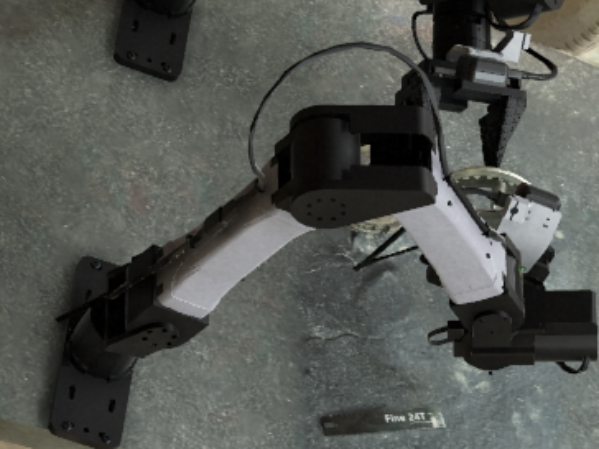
Measured from the camera, point 162,337 is 389 centimetres away.
Of point 333,217 and point 598,209, the one sitting further away is point 598,209.
Looking through the camera, point 124,393 is about 397 centimetres away.
Point 451,9 sits 411 centimetres from the camera.
From the look of it, point 78,119 is 413 centimetres from the camera.
